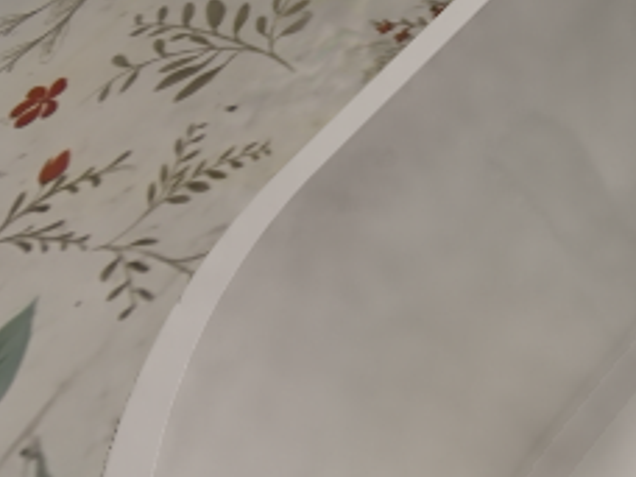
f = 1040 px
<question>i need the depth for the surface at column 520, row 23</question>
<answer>4.7 in</answer>
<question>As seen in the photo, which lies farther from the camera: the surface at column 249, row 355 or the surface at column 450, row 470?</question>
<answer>the surface at column 450, row 470</answer>
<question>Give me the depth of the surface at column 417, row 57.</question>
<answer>4.5 in</answer>
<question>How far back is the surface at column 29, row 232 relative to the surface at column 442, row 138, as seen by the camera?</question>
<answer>5.3 in</answer>
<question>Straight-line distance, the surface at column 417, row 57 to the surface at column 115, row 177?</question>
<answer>5.9 in</answer>
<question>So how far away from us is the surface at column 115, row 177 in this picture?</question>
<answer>10.0 in</answer>
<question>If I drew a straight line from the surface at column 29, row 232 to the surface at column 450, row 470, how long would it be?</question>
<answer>5.8 in</answer>
